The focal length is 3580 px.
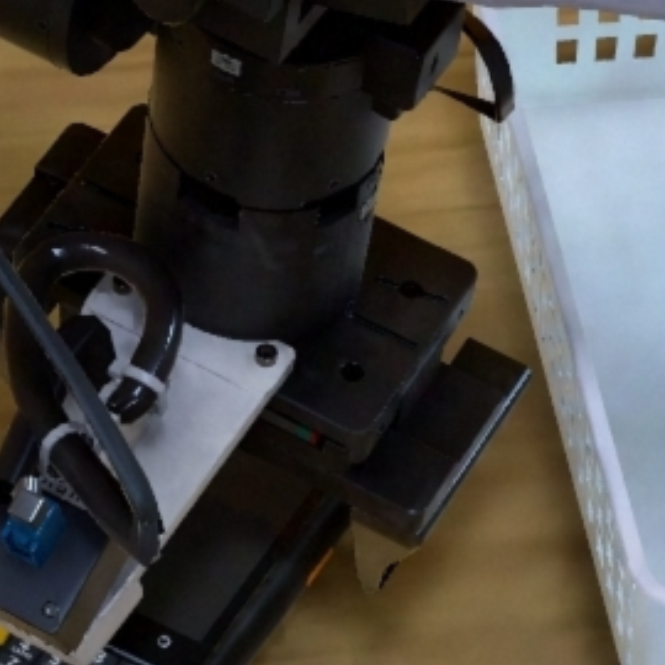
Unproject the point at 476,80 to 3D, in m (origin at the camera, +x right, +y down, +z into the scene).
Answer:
(0.044, -0.078, 1.101)

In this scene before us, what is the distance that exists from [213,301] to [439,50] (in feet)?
0.316

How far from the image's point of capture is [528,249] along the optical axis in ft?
3.316

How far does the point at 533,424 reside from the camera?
3.313ft

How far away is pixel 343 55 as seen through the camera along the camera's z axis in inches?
31.19

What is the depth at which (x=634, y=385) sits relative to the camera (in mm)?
1018

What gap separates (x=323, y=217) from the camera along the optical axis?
33.06 inches

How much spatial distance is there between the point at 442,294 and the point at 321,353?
1.45 inches

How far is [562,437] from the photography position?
3.274ft

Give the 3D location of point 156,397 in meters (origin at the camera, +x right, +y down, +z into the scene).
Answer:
(-0.041, 0.015, 0.837)

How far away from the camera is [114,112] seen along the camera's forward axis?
1.083 meters

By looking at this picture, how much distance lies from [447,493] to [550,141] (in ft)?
0.729

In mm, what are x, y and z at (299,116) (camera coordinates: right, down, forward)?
(-7, -48, 802)

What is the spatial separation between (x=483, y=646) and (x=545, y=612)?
2.1 centimetres

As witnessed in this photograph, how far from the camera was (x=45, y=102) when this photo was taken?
3.557ft

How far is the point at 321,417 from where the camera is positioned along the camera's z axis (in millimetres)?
860
